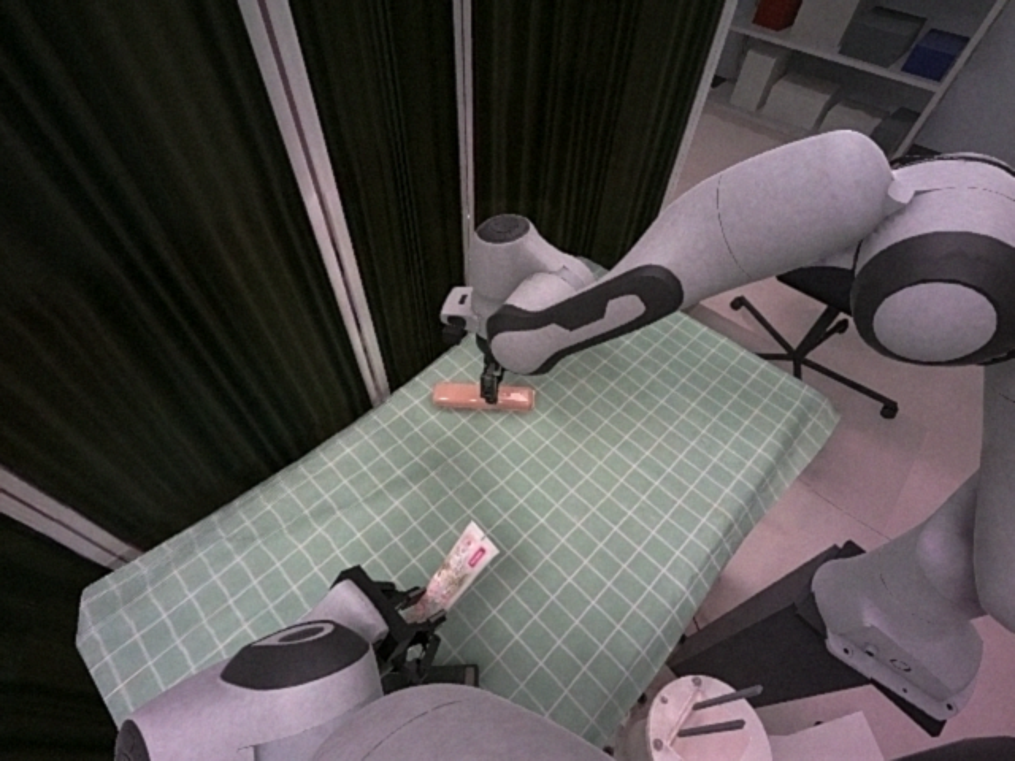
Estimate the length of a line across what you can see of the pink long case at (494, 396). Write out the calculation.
Real span ≈ 19.1 cm
Endpoints: (433, 393), (532, 399)
Apparent span = sqrt((532 - 433)^2 + (399 - 393)^2) = 99 px
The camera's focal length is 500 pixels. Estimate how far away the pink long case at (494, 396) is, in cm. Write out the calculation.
Distance = focal length * real span / apparent span = 500 * 19.1 / 99 = 96.5 cm
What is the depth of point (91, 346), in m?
0.602
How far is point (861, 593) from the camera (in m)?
0.689
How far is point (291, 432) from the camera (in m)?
0.920
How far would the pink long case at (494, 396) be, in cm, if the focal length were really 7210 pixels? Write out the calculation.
Distance = focal length * real span / apparent span = 7210 * 19.1 / 99 = 1391.0 cm
